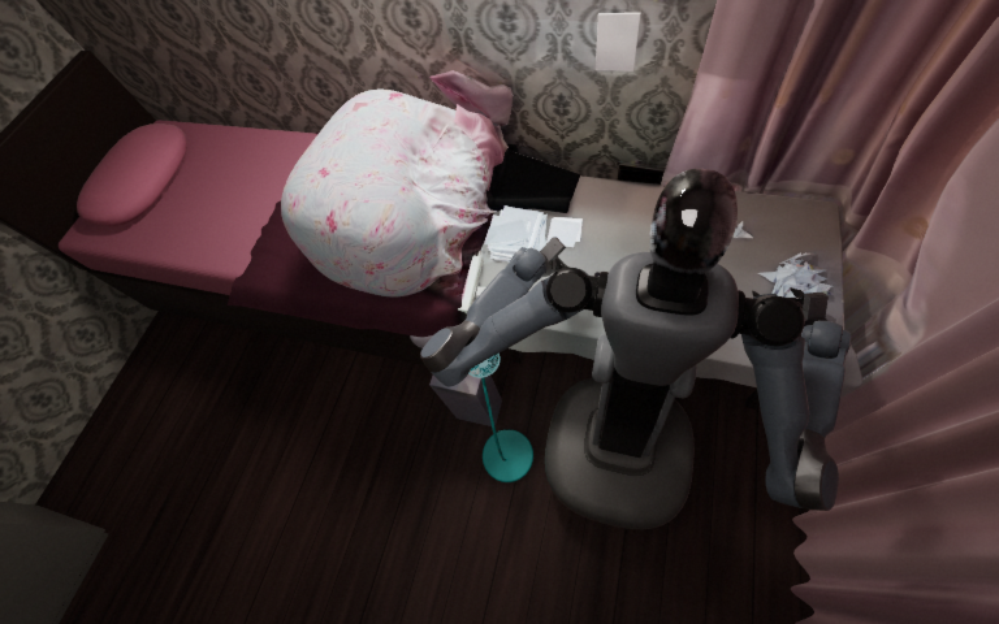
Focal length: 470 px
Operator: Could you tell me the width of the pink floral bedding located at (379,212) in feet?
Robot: Just about 2.1 feet.
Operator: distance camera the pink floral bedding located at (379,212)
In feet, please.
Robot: It's 4.6 feet away.
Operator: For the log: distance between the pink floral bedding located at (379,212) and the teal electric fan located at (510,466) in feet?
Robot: Somewhere around 4.1 feet.
